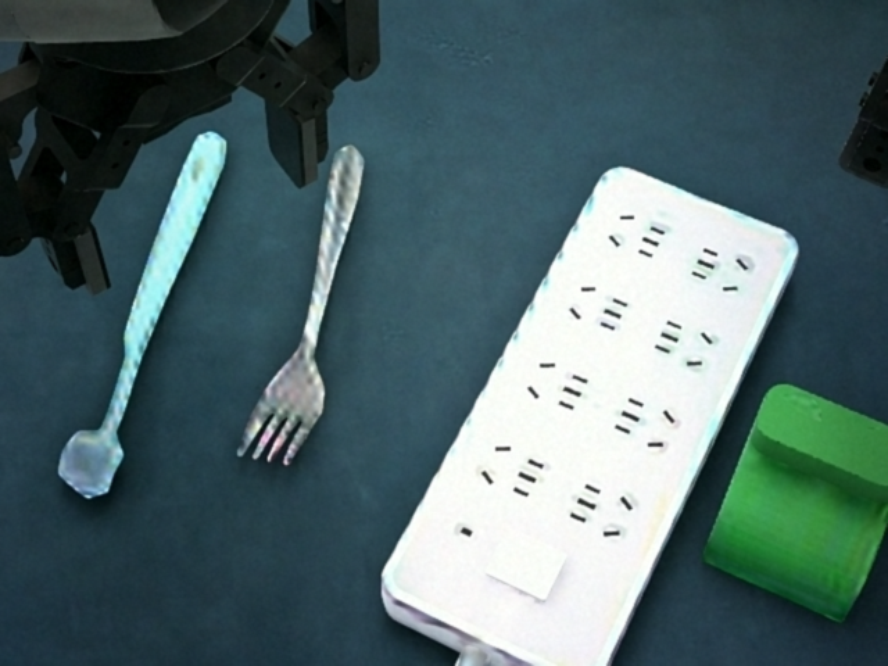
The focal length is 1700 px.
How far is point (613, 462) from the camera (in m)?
0.687
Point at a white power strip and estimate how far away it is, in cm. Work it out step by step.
Location: (593, 515)
Edges: (485, 385), (695, 482)
Size in pixels = sqrt((695 - 485)^2 + (482 - 385)^2) = 231 px
Real size: about 9.4 cm
Depth = focal length * real size / size in pixels = 1700 * 9.4 / 231 = 69.2 cm
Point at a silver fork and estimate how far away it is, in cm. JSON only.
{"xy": [296, 376], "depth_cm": 73.0}
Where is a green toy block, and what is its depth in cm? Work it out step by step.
Location: (786, 489)
Edges: (773, 592), (847, 408)
Size in pixels = sqrt((847 - 773)^2 + (592 - 408)^2) = 198 px
Real size: about 8.0 cm
Depth = focal length * real size / size in pixels = 1700 * 8.0 / 198 = 68.7 cm
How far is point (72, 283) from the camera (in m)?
0.553
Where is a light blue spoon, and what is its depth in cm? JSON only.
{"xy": [90, 454], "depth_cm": 70.8}
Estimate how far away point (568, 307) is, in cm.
72.6
